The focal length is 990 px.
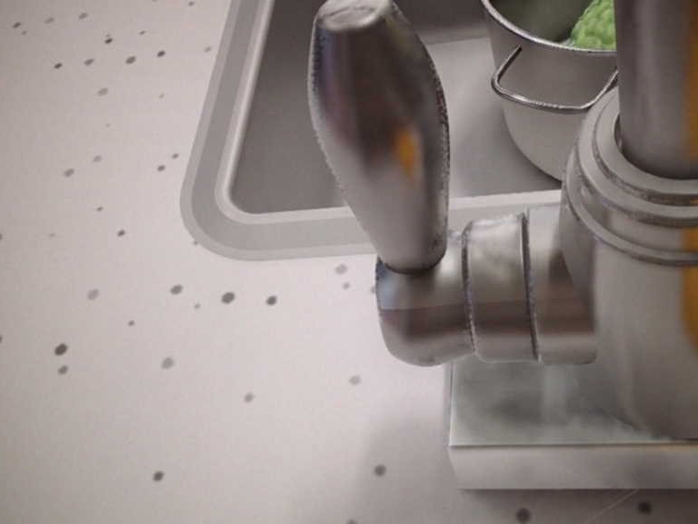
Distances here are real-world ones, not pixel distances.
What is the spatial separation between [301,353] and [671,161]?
115 millimetres

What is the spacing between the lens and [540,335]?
0.17 metres

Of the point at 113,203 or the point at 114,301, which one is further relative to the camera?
the point at 113,203

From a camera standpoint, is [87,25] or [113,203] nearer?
[113,203]

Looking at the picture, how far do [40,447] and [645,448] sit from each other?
14.0 cm

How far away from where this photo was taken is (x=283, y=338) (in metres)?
0.24

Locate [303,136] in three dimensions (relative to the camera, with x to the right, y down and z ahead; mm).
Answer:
(-15, -41, 326)

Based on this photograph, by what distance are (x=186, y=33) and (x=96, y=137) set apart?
4.9 centimetres

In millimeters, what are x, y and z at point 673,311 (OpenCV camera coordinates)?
(50, 8, 152)

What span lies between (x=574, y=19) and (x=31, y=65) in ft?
0.64

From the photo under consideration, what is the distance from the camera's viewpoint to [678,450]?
0.593ft

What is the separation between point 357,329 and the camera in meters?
0.23

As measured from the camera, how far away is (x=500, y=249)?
0.17 meters

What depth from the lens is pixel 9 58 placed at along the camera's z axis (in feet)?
1.12

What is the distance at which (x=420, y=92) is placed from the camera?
148 mm

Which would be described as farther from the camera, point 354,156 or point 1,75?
point 1,75

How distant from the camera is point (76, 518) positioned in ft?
0.73

